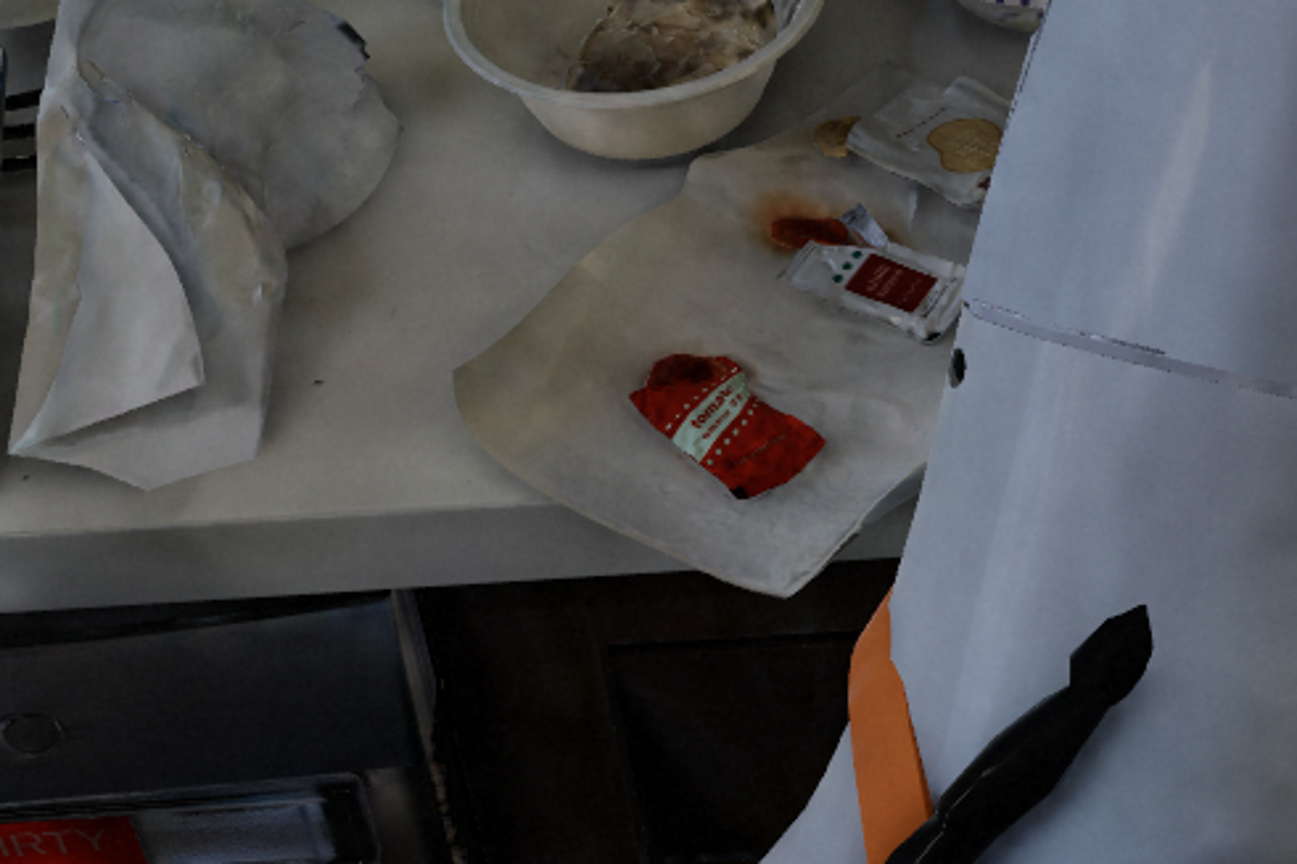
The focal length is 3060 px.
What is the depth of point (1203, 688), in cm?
49.3
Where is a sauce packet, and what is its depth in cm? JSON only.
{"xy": [883, 268], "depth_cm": 118.5}
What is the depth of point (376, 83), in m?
1.260
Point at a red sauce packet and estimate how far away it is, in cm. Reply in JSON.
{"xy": [730, 442], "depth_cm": 112.0}
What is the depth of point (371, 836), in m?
1.217
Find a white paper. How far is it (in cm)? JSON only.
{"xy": [188, 239], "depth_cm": 115.4}
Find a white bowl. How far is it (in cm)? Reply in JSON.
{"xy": [511, 6], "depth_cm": 127.7}
